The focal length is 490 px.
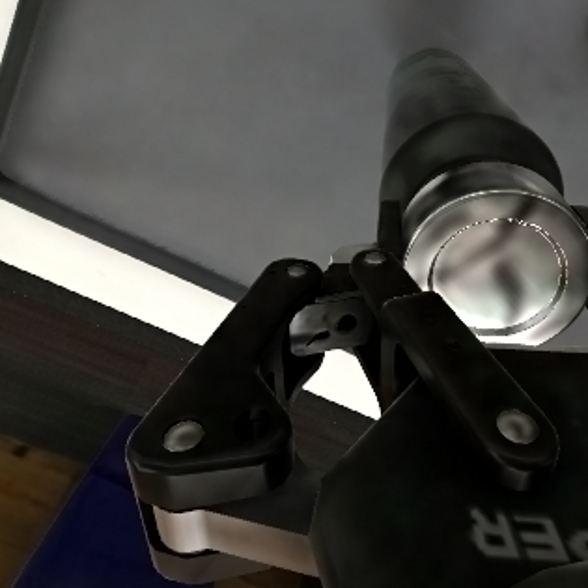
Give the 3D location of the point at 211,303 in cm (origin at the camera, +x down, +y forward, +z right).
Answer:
(0.2, 57.2, -8.3)

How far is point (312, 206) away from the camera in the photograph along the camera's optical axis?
483 millimetres

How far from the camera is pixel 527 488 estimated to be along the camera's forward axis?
0.07 meters

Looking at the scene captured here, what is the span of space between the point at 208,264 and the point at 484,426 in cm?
48.4

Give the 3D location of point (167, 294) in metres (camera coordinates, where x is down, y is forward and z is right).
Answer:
(-0.009, 0.572, -0.131)

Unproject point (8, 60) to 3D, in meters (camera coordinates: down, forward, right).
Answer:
(-0.202, 0.425, -0.237)

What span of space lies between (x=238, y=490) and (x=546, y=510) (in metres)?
0.04

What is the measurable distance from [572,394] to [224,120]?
1.377ft

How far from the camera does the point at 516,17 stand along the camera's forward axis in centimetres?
35.2

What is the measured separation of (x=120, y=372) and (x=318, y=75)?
1495 mm

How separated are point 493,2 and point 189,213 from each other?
34.9cm

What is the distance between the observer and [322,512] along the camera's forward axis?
0.07 m

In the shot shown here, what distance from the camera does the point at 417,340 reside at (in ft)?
0.29

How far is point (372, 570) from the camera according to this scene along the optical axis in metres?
0.07

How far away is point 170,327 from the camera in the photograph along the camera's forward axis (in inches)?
23.55

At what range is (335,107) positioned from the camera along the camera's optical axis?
422 millimetres

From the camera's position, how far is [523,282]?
0.443 ft
